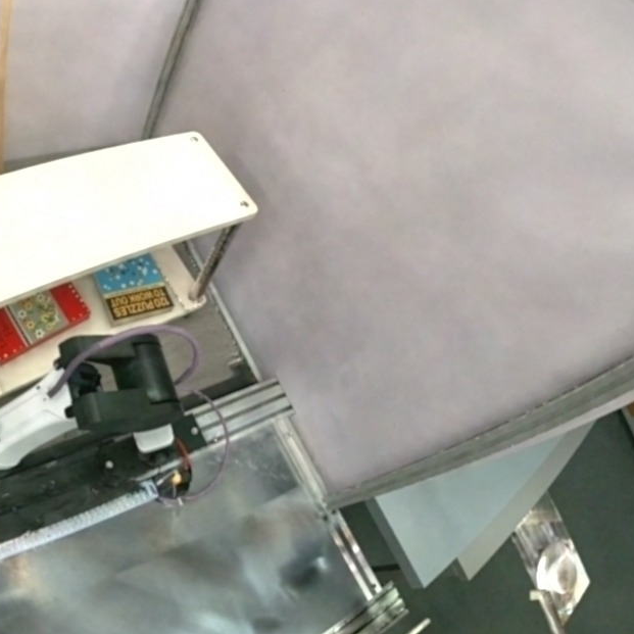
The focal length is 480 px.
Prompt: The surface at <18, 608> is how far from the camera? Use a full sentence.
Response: The distance from the camera to the surface at <18, 608> is 560 millimeters.

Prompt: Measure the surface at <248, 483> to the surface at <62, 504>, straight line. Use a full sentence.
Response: The surface at <248, 483> and the surface at <62, 504> sit about 353 millimeters from each other.

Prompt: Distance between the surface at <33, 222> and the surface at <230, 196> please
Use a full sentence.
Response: The Euclidean distance from the surface at <33, 222> to the surface at <230, 196> measures 311 millimeters.

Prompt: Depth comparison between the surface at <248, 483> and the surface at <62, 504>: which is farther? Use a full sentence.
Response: Of the surface at <248, 483> and the surface at <62, 504>, the more remote from the camera is the surface at <248, 483>.

